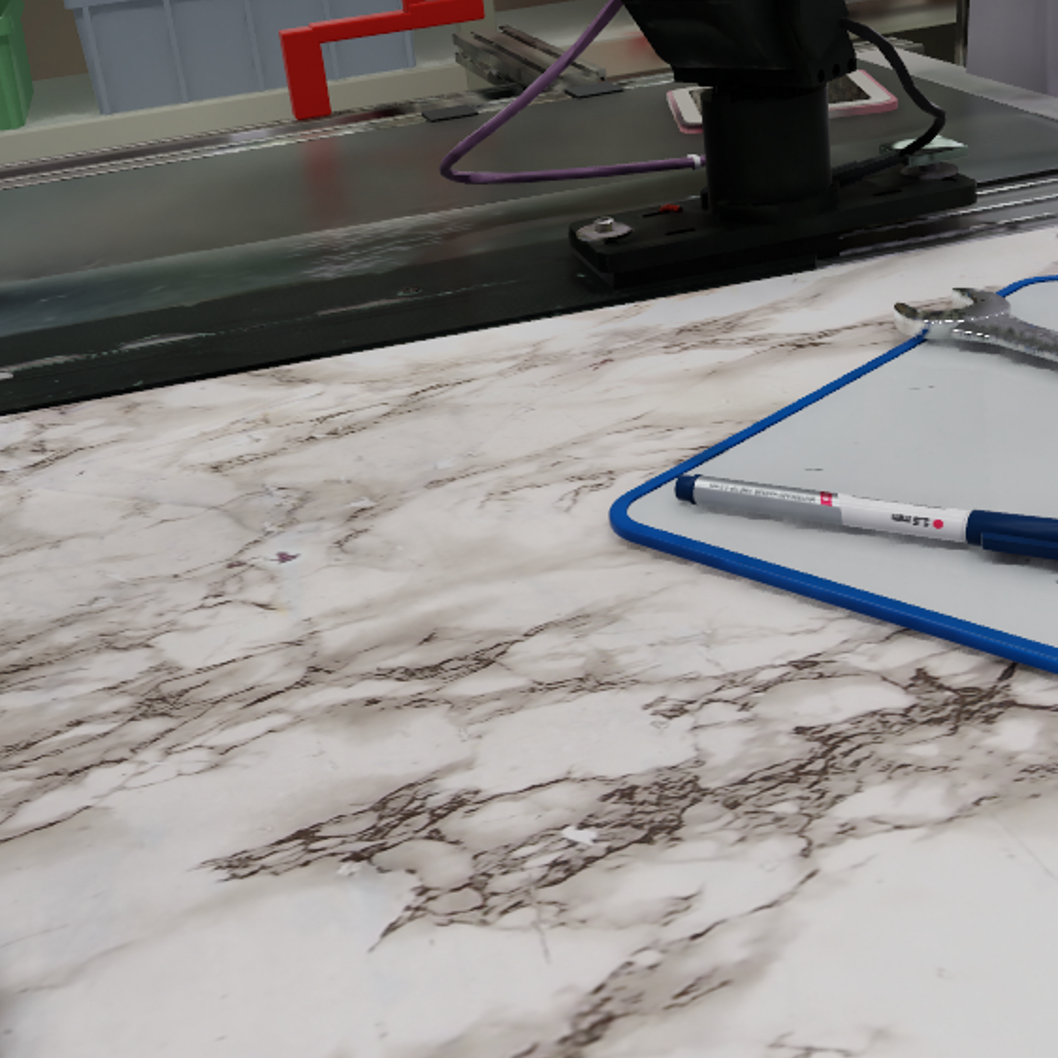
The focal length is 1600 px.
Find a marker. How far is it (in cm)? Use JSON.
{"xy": [849, 507], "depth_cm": 50.2}
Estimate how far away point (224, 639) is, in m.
0.495
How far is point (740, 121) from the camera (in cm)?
77.1
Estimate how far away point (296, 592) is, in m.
0.520
